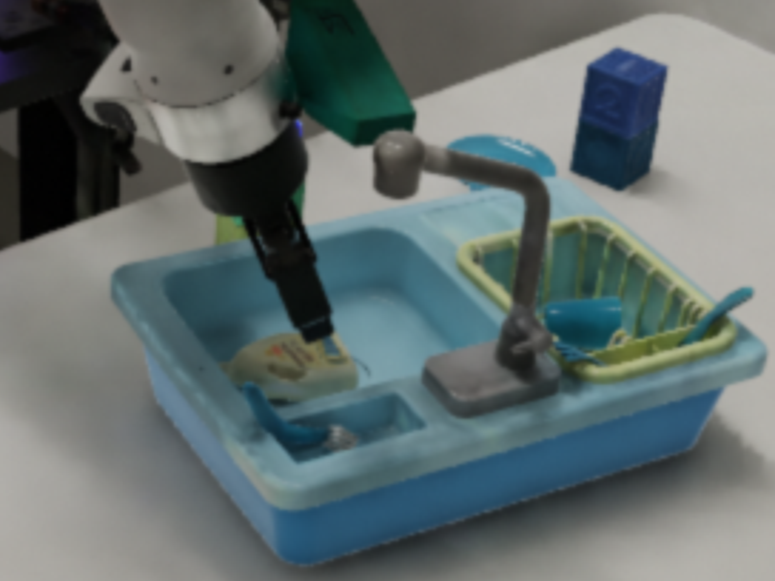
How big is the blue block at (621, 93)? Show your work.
Physical size ≈ 7.3 cm
Opposite edges: (609, 130), (635, 54)
Apparent size = sqrt((635 - 609)^2 + (130 - 54)^2) = 80 px
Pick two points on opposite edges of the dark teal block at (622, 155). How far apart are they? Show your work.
Physical size ≈ 7.2 cm
Opposite edges: (572, 155), (651, 155)
Apparent size = 651 - 572 = 79 px
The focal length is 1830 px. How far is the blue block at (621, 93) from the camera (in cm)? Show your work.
Distance from the camera = focal length * physical size / apparent size = 1830 * 7.3 / 80 = 167.0 cm
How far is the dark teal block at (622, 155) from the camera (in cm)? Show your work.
Distance from the camera = focal length * physical size / apparent size = 1830 * 7.2 / 79 = 166.8 cm
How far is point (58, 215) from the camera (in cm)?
174.1
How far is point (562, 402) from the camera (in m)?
1.197
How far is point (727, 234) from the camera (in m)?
1.605
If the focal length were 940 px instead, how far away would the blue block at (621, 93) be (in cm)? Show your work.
Distance from the camera = focal length * physical size / apparent size = 940 * 7.3 / 80 = 85.8 cm
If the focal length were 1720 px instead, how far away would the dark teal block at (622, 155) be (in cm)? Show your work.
Distance from the camera = focal length * physical size / apparent size = 1720 * 7.2 / 79 = 156.8 cm
